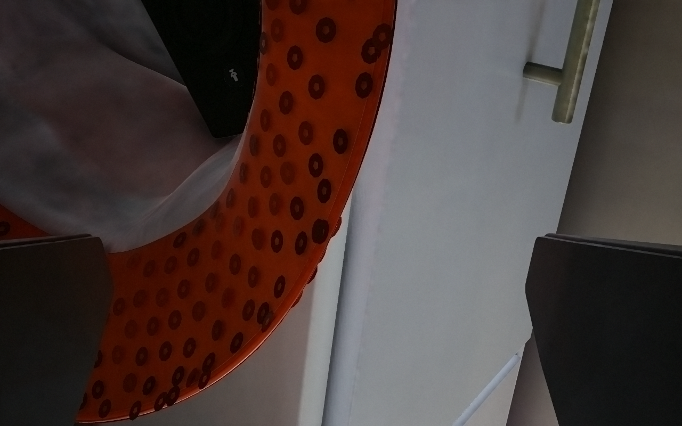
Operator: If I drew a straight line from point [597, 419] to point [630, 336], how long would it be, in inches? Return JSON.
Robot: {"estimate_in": 0.6}
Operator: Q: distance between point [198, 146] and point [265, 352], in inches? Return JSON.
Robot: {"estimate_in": 3.7}
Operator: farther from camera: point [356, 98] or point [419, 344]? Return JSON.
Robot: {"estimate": "point [419, 344]"}
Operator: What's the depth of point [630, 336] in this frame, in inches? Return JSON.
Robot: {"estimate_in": 3.3}
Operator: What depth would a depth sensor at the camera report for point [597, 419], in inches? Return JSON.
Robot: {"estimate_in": 3.7}
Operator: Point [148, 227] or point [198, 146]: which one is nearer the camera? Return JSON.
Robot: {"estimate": "point [148, 227]"}
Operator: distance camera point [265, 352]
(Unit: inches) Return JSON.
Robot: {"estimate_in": 12.6}
